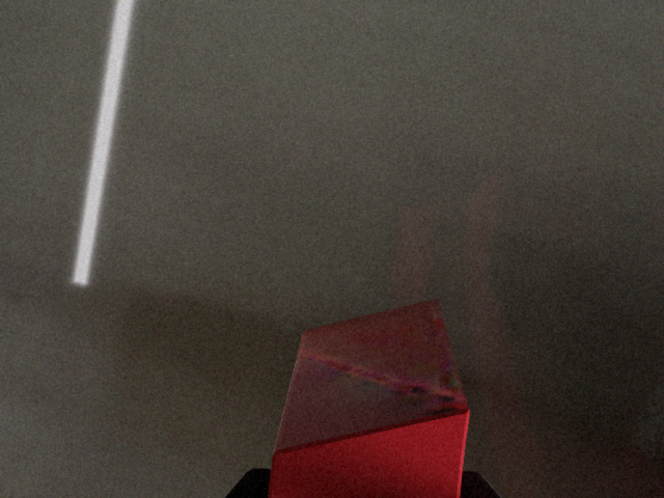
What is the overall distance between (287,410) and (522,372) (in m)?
0.09

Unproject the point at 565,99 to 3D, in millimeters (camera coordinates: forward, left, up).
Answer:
(160, -47, 30)

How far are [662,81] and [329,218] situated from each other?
7.3 centimetres

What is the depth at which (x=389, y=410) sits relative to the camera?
91mm

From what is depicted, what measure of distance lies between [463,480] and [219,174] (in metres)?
0.10

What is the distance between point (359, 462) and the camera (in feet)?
0.29

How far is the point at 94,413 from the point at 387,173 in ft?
0.32

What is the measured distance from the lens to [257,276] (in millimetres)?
184

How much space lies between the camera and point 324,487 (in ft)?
0.29

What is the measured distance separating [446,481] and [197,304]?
4.38 inches

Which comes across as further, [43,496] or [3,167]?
[43,496]

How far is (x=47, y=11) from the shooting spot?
18.0cm

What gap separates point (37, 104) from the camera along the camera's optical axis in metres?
0.19

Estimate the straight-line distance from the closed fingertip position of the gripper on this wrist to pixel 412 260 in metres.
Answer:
0.07

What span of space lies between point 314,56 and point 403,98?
2.1 cm

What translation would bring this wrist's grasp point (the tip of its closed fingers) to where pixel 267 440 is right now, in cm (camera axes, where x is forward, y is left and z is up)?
(8.1, 2.0, -1.0)

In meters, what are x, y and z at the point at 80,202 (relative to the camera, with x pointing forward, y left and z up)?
(0.190, 0.060, 0.011)

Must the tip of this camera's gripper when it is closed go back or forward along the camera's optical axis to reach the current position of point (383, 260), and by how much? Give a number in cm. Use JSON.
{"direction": "forward", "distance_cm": 6.3}

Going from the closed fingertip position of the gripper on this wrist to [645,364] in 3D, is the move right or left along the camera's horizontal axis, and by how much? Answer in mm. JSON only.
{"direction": "right", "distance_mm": 62}

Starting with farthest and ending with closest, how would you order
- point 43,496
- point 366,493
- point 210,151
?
point 43,496 → point 210,151 → point 366,493

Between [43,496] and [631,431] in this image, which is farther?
[43,496]

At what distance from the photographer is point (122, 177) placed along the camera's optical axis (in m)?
0.19

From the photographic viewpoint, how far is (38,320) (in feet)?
0.66

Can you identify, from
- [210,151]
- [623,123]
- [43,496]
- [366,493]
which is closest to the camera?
[366,493]

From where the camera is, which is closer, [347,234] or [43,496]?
[347,234]

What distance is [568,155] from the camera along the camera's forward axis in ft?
0.53

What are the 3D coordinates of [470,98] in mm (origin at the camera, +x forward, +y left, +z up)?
(164, -28, 31)
